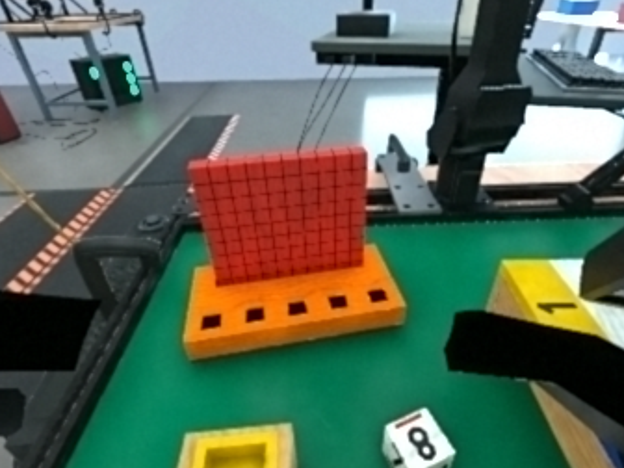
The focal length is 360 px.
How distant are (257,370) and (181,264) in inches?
6.88

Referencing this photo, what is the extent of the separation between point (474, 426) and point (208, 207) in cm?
25.7

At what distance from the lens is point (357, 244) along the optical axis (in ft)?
1.123

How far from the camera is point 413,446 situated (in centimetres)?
21.4

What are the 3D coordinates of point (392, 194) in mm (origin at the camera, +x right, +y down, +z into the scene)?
(116, -53, 492)

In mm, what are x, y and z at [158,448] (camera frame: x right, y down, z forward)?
(-101, 146, 255)

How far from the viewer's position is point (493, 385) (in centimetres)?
27.5

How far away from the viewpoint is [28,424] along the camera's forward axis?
59.5cm

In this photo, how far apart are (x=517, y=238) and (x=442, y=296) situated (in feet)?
0.493

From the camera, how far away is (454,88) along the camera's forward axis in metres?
0.395

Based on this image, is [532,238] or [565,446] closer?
[565,446]

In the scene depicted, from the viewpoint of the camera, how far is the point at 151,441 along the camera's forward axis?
0.853 feet

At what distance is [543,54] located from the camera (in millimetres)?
997

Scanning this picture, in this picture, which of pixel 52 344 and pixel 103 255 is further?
pixel 103 255

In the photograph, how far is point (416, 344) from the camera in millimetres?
311

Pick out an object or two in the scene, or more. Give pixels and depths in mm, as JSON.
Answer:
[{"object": "die", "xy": [409, 455], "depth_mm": 210}, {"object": "red square plate", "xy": [318, 205], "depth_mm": 312}, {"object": "stand", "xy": [353, 309], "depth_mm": 311}, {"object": "keyboard", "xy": [561, 75], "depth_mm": 834}]

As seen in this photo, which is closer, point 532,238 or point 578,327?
point 578,327

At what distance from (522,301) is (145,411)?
27.8 centimetres
